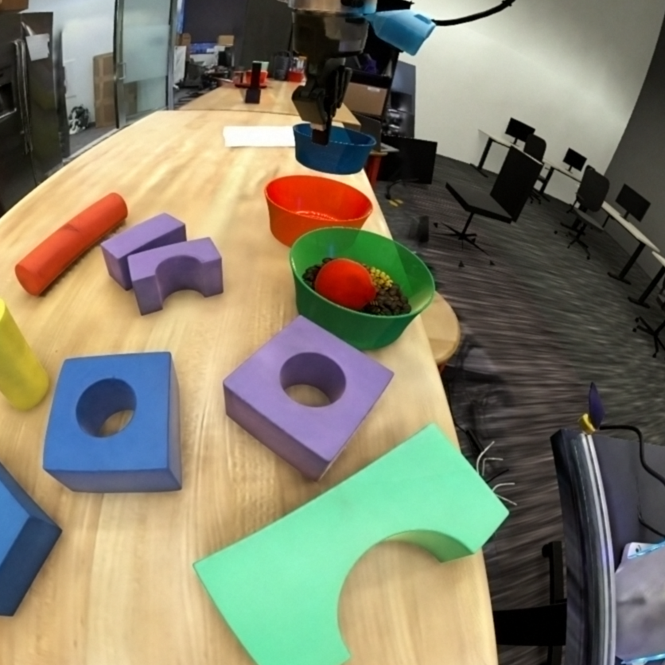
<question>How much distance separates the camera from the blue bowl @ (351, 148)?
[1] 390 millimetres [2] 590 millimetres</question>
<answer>1</answer>
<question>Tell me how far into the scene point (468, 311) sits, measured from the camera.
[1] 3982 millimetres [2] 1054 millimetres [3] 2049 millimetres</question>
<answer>3</answer>
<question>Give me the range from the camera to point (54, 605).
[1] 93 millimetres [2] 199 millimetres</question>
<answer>1</answer>
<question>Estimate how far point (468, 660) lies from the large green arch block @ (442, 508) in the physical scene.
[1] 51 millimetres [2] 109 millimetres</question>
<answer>2</answer>
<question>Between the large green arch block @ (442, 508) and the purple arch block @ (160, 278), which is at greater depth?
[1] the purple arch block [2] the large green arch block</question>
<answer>1</answer>
